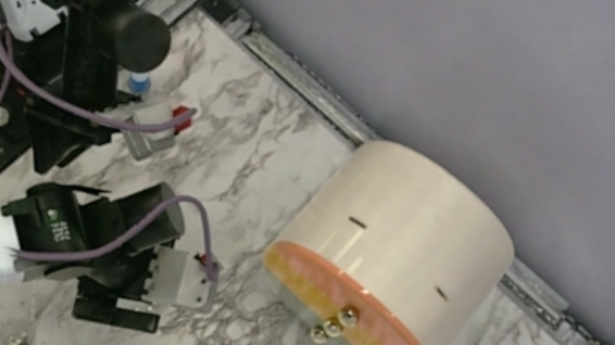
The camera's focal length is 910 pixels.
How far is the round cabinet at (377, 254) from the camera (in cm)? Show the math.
Physical span ≈ 21.5 cm
Endpoints: (307, 204), (470, 320)
Span in the image = √((470 - 307)² + (320 - 204)²) = 200 px
Distance = focal length × physical span / span in the image = 910 × 21.5 / 200 = 97.8 cm
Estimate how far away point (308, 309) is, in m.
1.10
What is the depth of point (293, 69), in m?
1.31
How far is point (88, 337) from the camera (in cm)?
113.6
